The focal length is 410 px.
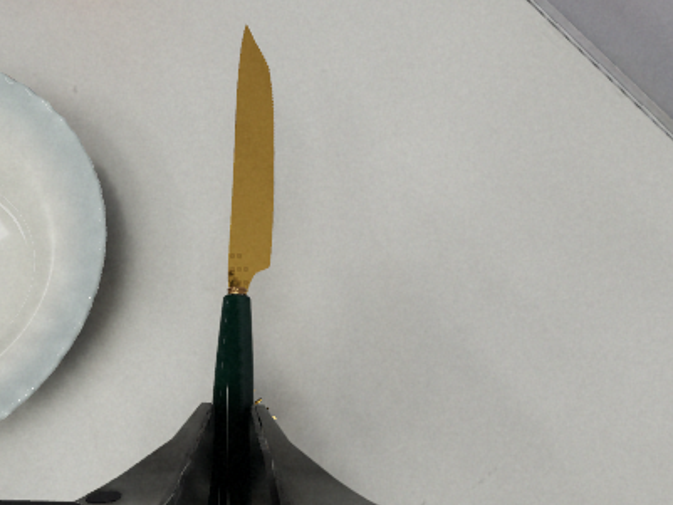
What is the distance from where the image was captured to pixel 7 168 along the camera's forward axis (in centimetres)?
21.1

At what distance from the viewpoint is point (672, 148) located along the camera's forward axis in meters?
0.342

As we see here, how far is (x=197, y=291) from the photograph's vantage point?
225 mm

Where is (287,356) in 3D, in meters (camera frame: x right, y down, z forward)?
(-0.031, 0.061, 0.223)

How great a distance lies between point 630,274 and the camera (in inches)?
11.67

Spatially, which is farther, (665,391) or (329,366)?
(665,391)

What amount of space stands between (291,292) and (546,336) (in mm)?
152

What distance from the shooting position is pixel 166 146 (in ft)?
0.842

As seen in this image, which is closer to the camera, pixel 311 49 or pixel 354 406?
pixel 354 406

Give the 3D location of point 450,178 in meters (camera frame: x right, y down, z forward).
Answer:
(0.063, -0.039, 0.294)

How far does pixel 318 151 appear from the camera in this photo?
28.0 centimetres

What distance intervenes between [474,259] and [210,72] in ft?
0.672

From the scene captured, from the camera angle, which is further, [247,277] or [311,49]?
[311,49]

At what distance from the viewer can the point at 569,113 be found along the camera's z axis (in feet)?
1.100

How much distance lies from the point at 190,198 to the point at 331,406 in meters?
0.149

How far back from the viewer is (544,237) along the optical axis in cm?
29.3

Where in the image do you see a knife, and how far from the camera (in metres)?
[252, 148], 0.174 metres

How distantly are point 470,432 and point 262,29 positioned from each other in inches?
11.30
